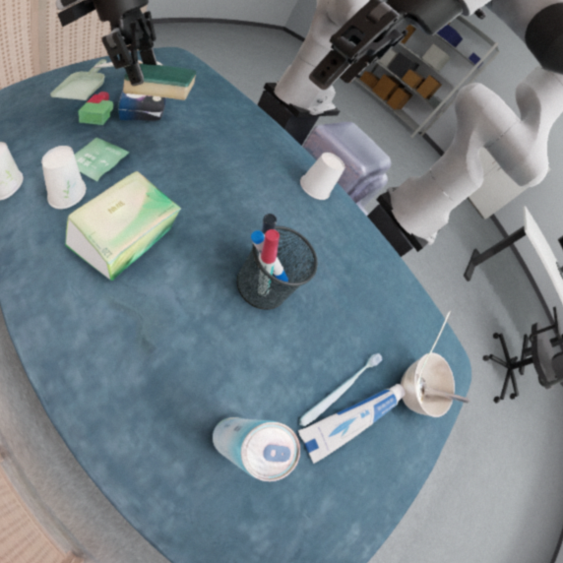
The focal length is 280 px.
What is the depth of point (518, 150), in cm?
36.3
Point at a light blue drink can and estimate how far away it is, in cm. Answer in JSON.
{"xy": [240, 445], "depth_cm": 20.8}
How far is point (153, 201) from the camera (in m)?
0.347
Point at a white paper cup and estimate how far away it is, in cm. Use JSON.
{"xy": [8, 174], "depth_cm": 28.5}
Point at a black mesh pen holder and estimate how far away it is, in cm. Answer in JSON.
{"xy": [254, 265], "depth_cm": 35.2}
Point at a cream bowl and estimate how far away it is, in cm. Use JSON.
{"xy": [436, 405], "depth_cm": 44.0}
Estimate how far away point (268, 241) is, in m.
0.290
